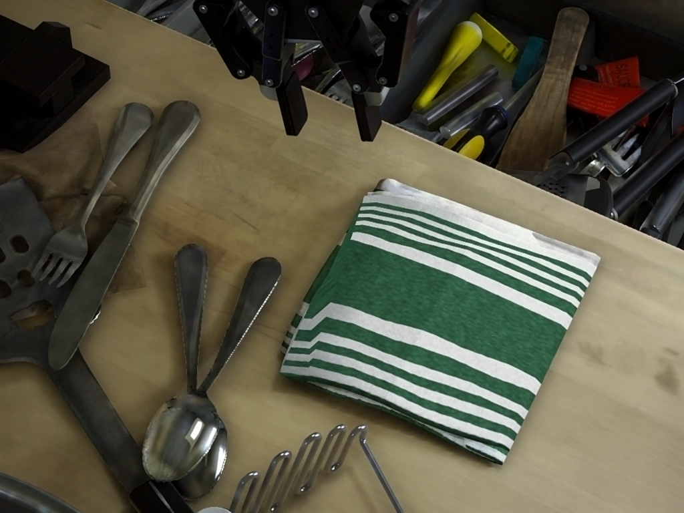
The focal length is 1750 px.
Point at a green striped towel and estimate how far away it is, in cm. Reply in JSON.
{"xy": [453, 320], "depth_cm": 113.0}
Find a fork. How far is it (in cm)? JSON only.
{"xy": [127, 132], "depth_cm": 123.0}
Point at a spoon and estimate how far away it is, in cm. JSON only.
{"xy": [186, 429], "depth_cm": 105.4}
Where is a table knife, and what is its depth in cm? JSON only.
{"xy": [77, 315], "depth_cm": 113.0}
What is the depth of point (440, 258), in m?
1.161
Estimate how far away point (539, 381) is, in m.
1.112
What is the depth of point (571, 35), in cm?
152.8
